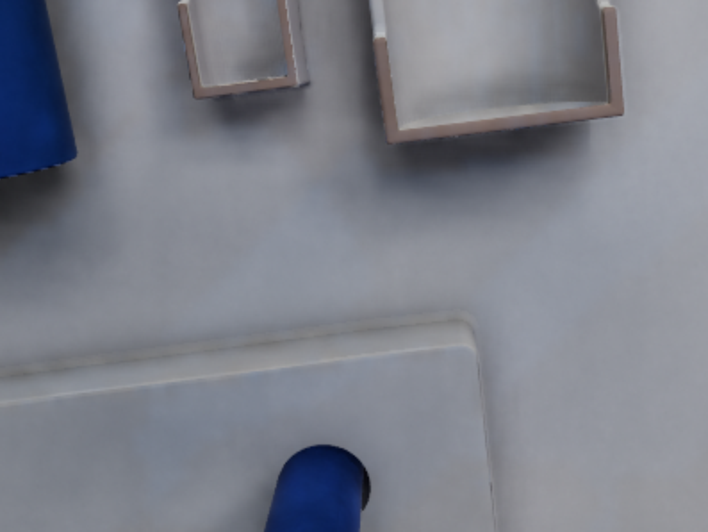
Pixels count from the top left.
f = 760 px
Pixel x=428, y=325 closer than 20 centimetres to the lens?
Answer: Yes
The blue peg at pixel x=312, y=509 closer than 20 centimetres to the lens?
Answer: Yes
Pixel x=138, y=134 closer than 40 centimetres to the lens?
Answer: Yes
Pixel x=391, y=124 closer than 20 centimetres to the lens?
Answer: Yes
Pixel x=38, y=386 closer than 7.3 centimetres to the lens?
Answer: No
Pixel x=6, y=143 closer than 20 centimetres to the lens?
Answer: Yes
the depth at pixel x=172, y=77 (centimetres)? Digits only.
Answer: 14.0
